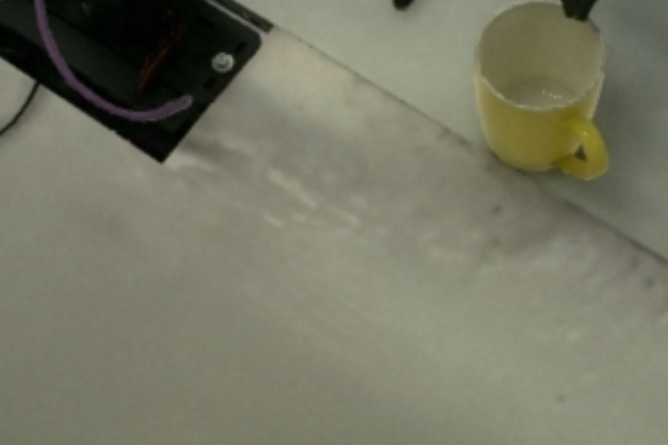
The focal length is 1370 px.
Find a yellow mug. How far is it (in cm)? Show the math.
Position in the image: (520, 62)
Endpoints: (476, 90), (601, 88)
Size in the image = √((601 − 476)² + (90 − 88)²) = 125 px
True size ≈ 7.7 cm
Depth = focal length × true size / size in the image = 1370 × 7.7 / 125 = 84.4 cm
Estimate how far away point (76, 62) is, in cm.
99.4
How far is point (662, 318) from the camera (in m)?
0.875
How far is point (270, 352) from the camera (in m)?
0.882
